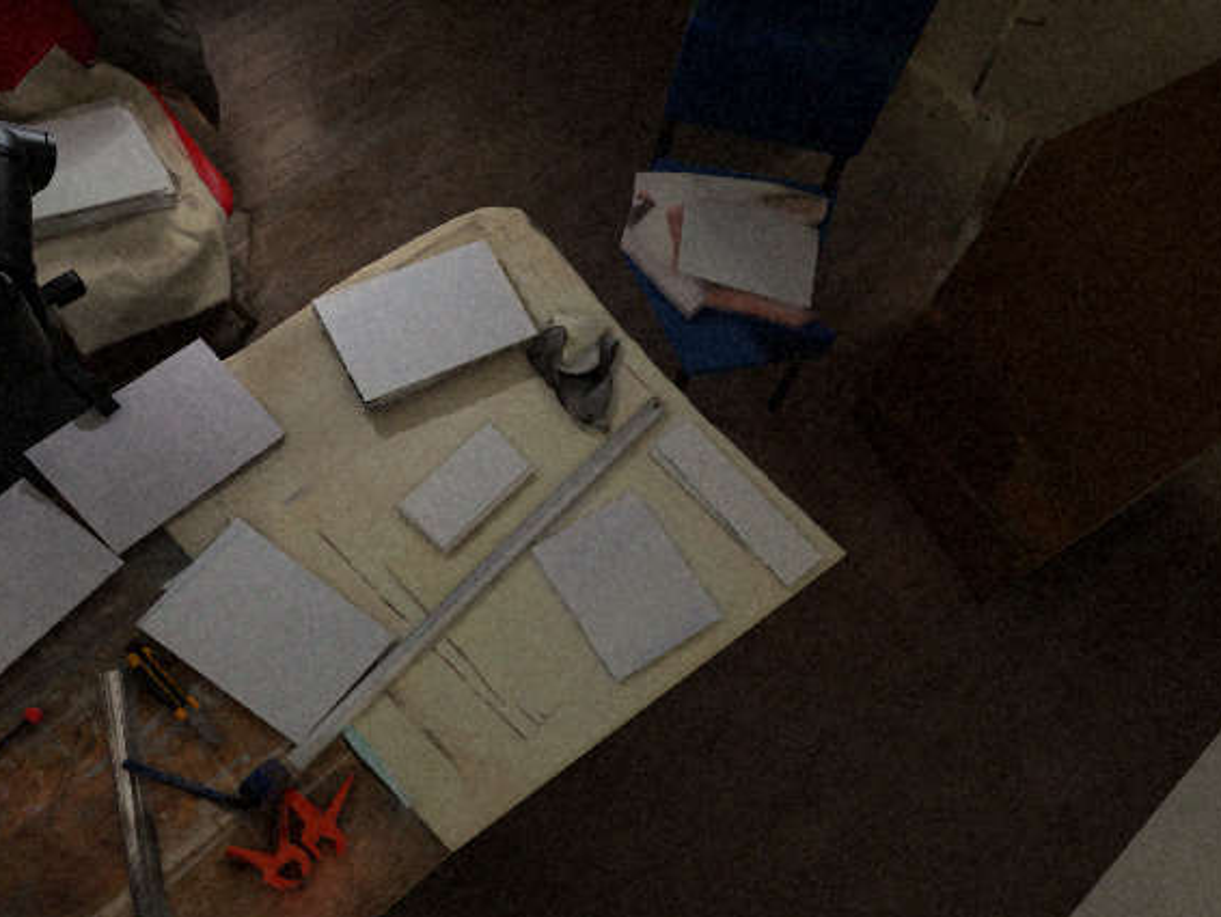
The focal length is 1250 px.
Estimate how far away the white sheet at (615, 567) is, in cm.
202.4
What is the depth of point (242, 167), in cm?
289.8
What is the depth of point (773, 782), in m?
2.675
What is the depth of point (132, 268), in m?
2.290
